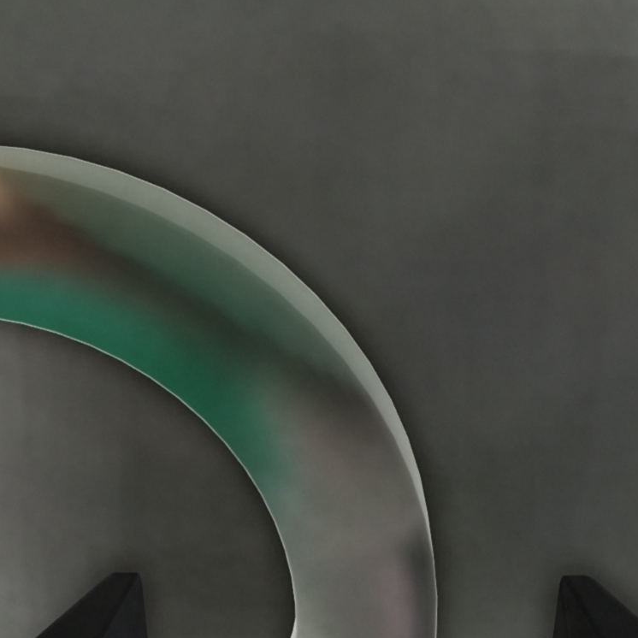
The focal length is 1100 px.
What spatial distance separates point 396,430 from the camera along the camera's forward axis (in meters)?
0.106

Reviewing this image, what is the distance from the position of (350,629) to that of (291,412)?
2.4 centimetres

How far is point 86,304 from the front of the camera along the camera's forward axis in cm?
10.0

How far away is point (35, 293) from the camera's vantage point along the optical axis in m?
0.100

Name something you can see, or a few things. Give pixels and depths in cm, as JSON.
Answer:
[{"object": "tape roll", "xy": [334, 428], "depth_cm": 10.3}]

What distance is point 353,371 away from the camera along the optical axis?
4.00 inches

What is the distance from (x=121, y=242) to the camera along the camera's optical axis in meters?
0.098

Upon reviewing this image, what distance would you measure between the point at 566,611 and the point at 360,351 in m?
0.032

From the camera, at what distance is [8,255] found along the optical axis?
0.099 m

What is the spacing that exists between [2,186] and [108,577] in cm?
3.9

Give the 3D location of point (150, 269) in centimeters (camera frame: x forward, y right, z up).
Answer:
(9.9, -1.5, 0.4)

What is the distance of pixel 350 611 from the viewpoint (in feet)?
0.357

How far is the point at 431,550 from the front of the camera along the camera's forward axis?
0.107 m

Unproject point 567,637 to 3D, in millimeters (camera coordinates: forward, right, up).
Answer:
(105, 24, -31)
